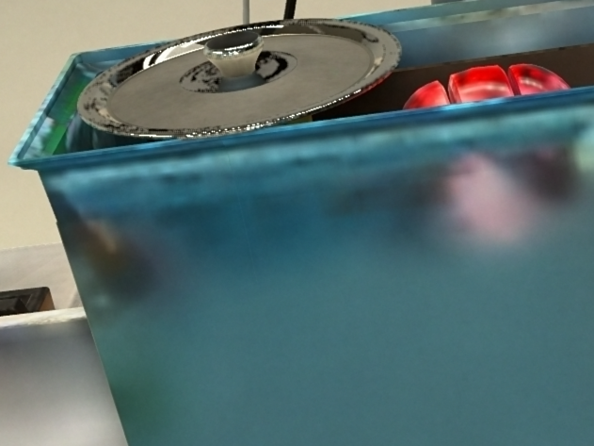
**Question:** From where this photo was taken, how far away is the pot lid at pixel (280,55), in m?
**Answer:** 0.87

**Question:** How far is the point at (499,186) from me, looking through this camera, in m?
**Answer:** 0.83

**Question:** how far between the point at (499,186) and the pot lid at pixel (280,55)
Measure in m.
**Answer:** 0.09

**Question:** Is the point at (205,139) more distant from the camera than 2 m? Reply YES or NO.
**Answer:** NO

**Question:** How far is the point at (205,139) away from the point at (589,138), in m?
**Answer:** 0.11

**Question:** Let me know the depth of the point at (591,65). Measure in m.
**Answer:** 0.89

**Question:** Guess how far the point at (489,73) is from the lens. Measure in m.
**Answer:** 0.85

